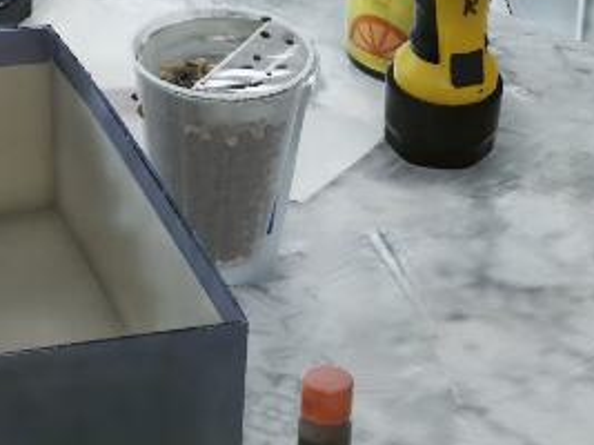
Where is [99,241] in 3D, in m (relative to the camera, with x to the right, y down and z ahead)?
(-0.106, 0.010, 2.582)

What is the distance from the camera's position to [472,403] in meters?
2.52

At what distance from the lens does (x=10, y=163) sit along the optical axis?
2.63 m

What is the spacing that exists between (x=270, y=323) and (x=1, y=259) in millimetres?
154

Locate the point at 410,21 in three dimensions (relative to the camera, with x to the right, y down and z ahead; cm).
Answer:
(6.5, -11.5, 277.2)

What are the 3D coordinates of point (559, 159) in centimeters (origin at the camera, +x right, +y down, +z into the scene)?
(14.9, -3.6, 274.3)

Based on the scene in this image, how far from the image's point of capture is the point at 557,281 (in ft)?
8.63

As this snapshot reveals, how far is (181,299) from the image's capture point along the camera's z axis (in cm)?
245.6

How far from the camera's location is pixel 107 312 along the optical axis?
101.28 inches

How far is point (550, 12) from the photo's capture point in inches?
141.81

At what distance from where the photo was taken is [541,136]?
2.76 metres

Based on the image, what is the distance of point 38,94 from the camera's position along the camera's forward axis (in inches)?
103.11

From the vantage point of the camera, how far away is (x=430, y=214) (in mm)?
2683

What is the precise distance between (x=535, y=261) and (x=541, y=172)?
96 mm
